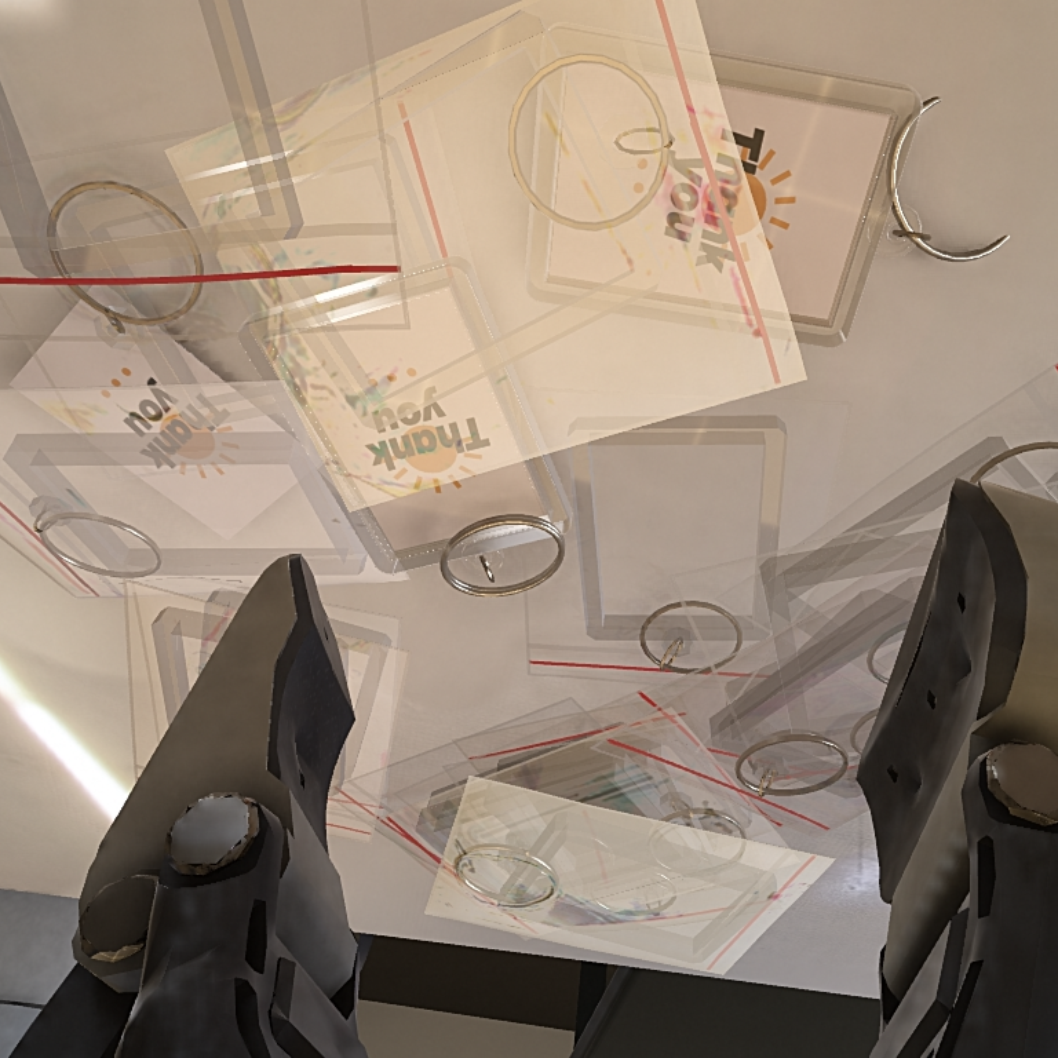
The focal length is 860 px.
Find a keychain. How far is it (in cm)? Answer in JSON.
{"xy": [796, 86], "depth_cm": 13.5}
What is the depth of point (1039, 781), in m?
0.073
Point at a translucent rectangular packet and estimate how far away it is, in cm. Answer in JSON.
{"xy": [631, 878], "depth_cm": 21.2}
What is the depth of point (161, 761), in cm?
9.2
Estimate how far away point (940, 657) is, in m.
0.104
